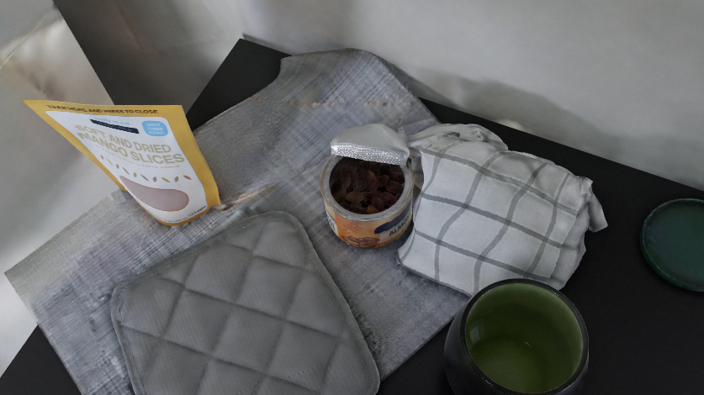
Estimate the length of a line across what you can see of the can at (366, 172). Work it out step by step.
Actual span ~ 11.9 cm
Edges: (366, 123), (366, 249)
Span in the image = 249 - 123 = 126 px
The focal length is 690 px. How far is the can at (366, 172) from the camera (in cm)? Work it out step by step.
Depth = focal length * actual span / span in the image = 690 * 11.9 / 126 = 65.2 cm
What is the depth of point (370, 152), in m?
0.630
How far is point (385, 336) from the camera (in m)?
0.618
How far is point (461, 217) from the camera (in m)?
0.604
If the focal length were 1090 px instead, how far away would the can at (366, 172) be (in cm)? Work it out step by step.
Depth = focal length * actual span / span in the image = 1090 * 11.9 / 126 = 102.9 cm
